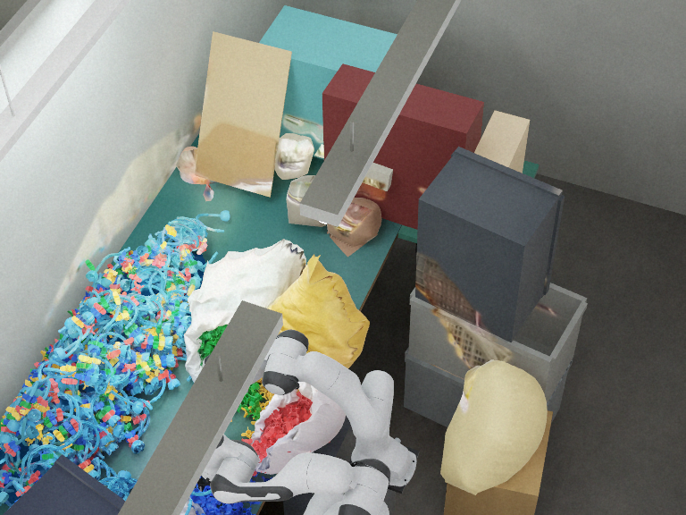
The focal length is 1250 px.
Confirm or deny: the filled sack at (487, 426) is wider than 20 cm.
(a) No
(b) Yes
(b) Yes
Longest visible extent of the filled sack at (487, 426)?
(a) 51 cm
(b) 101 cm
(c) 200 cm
(a) 51 cm
